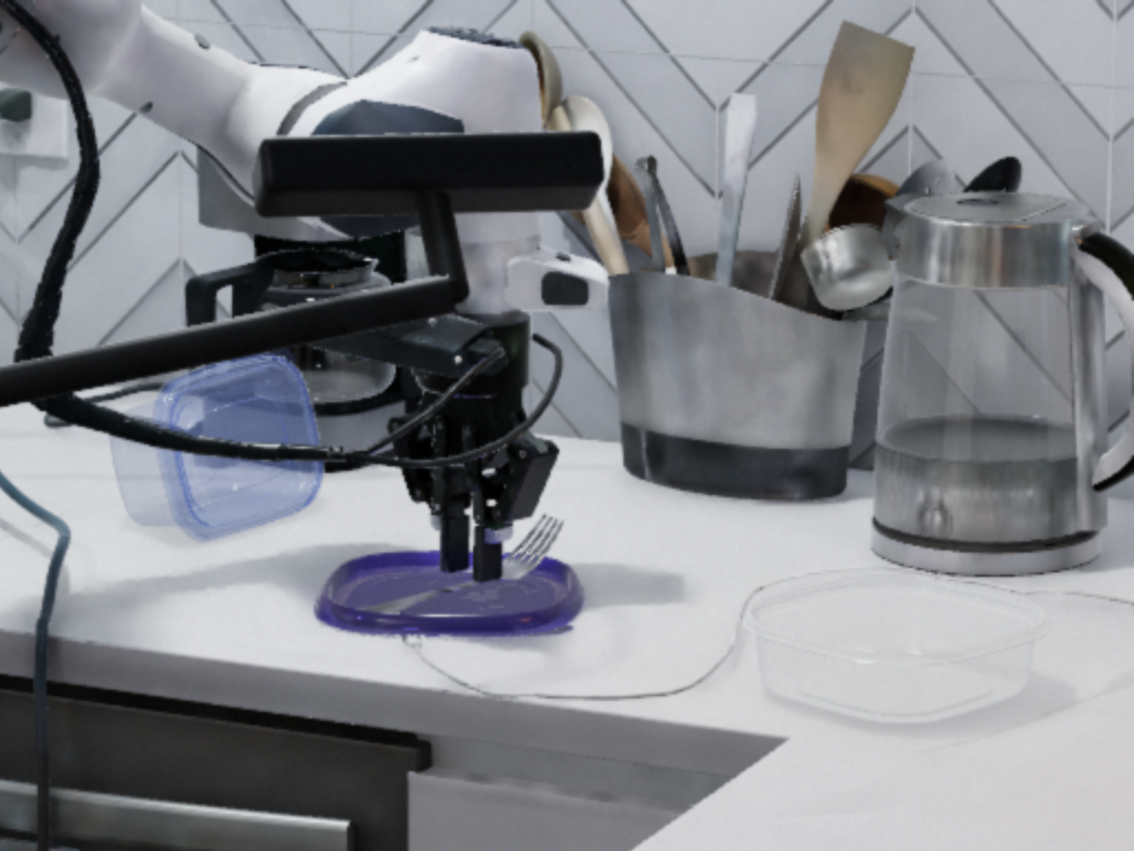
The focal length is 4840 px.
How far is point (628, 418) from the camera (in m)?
3.49
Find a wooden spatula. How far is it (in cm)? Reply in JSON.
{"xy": [865, 65], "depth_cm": 336.9}
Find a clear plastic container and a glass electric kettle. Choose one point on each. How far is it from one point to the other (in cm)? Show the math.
Clear plastic container: pixel (874, 622), depth ≈ 305.0 cm
Glass electric kettle: pixel (987, 356), depth ≈ 320.0 cm
Difference across the image ≈ 19.4 cm
Depth difference = 320.0 - 305.0 = 15.0 cm
Total distance = √(difference across the image² + depth difference²) = √(19.4² + 15.0²) = 24.5 cm
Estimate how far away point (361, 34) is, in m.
3.63
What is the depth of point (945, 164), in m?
3.36
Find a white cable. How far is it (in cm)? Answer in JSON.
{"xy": [410, 642], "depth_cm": 306.5}
